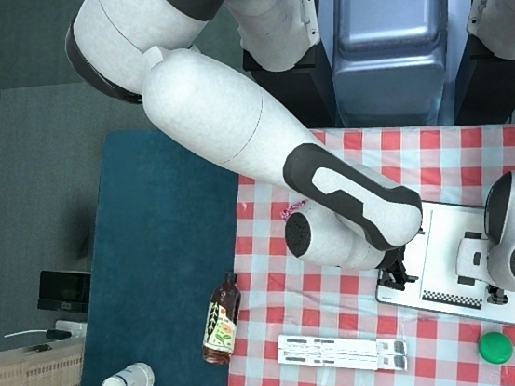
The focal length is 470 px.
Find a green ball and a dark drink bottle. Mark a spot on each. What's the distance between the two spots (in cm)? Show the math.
Green ball: at (503, 349), depth ≈ 88.2 cm
Dark drink bottle: at (223, 337), depth ≈ 101.6 cm
Difference across the image ≈ 54.6 cm
Depth difference = 101.6 − 88.2 = 13.4 cm
Straight-line distance = √(difference across the image² + depth difference²) = √(54.6² + 13.4²) = 56.2 cm
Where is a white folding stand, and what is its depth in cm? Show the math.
Pixel: (289, 354)
Edges: (278, 349), (405, 355)
Size in the image = √((405 − 278)² + (355 − 349)²) = 127 px
Actual size ≈ 27.4 cm
Depth = focal length × actual size / size in the image = 470 × 27.4 / 127 = 101.4 cm
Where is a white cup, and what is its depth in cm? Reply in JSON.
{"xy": [140, 379], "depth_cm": 106.8}
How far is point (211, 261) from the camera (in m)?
1.098
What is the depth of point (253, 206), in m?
1.081
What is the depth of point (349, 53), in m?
1.057
